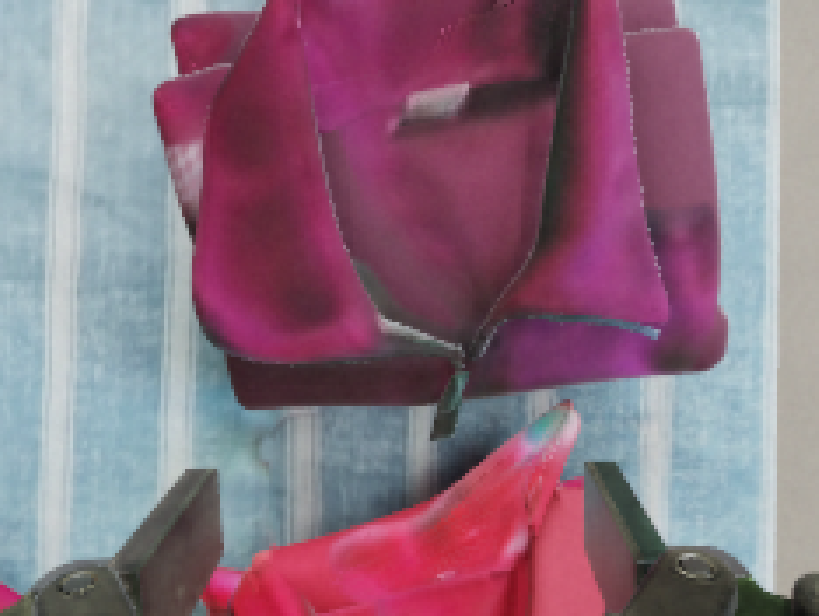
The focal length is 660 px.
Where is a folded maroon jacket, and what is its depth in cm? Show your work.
Pixel: (498, 141)
Edge pixels: (185, 222), (713, 156)
Size in the image = sqrt((713 - 185)^2 + (222 - 156)^2) = 532 px
Physical size ≈ 23.4 cm
Distance = focal length * physical size / size in the image = 660 * 23.4 / 532 = 29.0 cm
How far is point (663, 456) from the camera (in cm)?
42.2
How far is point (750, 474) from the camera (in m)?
0.422
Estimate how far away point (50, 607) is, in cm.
9.6
